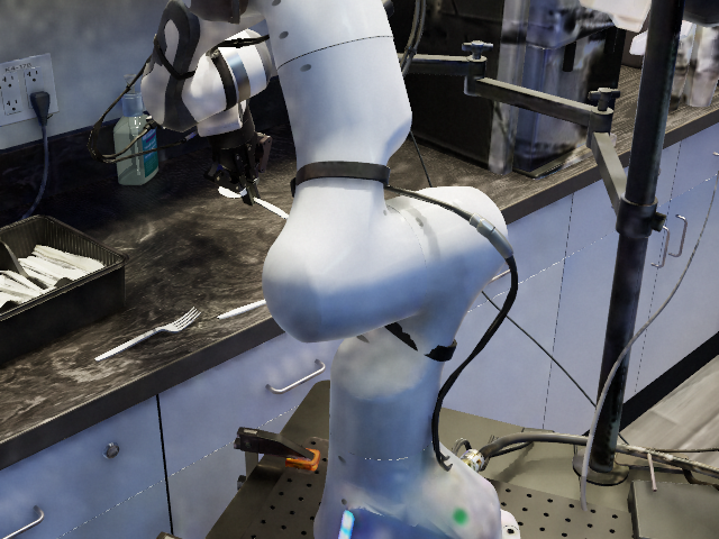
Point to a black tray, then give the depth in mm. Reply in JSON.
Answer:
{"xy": [32, 330], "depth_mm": 1318}

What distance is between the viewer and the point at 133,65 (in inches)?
71.32

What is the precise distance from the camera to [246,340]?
4.595 feet

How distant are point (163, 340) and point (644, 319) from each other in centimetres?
143.5

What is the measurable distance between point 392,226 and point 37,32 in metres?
1.056

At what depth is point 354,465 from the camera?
3.154 ft

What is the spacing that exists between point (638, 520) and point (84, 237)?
2.874ft

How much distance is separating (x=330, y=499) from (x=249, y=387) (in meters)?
0.478

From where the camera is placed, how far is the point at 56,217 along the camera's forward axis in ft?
5.552

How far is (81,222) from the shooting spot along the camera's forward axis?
167.5 cm

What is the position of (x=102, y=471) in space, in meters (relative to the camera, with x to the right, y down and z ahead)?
(-0.346, 0.272, 1.310)

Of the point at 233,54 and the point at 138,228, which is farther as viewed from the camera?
the point at 138,228

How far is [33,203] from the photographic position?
1738 millimetres

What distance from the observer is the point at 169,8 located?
1.140m

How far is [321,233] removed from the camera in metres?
0.826

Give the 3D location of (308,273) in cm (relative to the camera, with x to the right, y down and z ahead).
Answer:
(-4.3, 0.3, 81.1)

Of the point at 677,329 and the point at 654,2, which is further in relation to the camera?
the point at 677,329

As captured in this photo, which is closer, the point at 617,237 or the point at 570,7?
the point at 570,7
